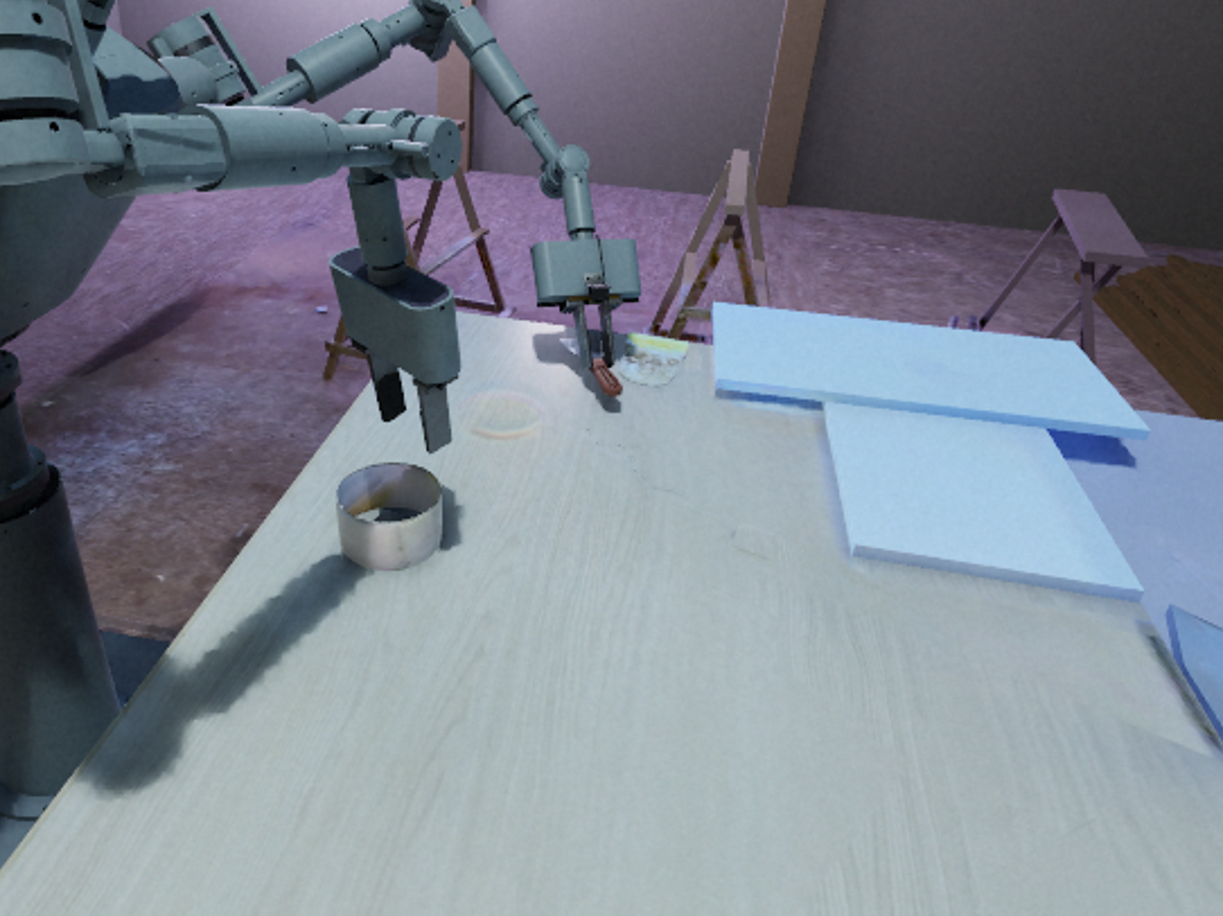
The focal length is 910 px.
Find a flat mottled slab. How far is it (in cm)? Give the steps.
Pixel: (653, 362)
Edges: (623, 356), (678, 365)
Span in pixels = √((678 - 623)² + (365 - 356)²) = 56 px
Actual span ≈ 8.7 cm
Distance = focal length · actual span / span in pixels = 910 · 8.7 / 56 = 141.4 cm
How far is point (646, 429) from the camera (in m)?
1.244
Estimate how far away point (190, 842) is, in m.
0.681
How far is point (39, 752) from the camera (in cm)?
132.8
